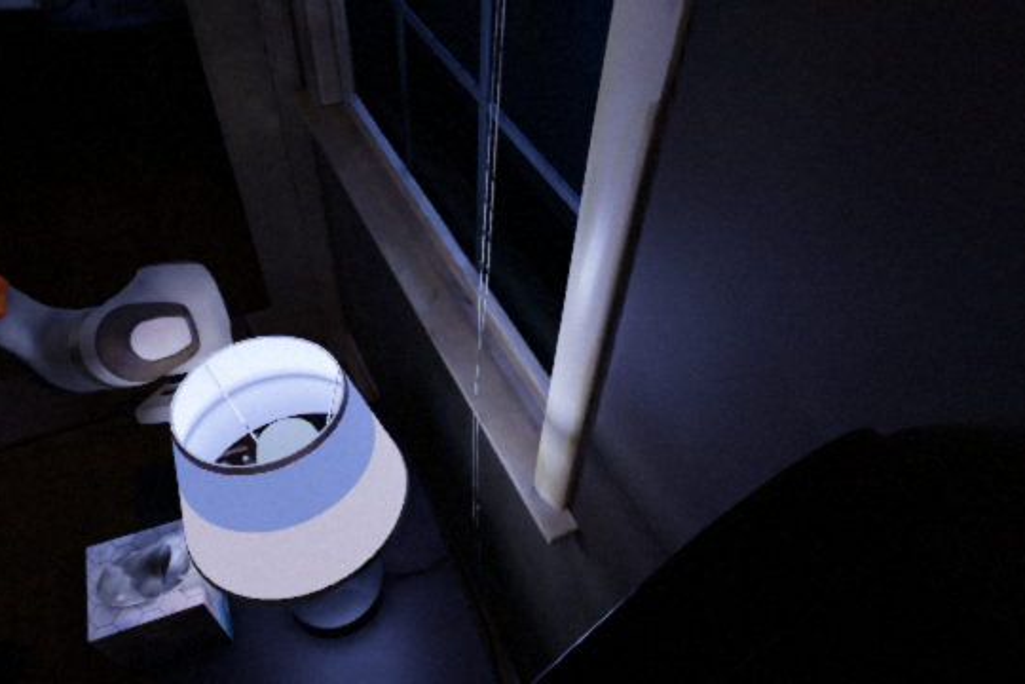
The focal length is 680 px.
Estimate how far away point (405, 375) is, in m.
1.419
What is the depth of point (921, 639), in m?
0.294
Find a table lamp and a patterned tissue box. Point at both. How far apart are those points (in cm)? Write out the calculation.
Table lamp: at (257, 536), depth: about 58.5 cm
Patterned tissue box: at (128, 595), depth: about 73.8 cm
Offset across the image: about 23.6 cm
Depth offset = 73.8 - 58.5 = 15.3 cm
Distance = sqrt(offset across the image^2 + depth offset^2) = sqrt(23.6^2 + 15.3^2) = 28.1 cm
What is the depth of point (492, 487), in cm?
108.3
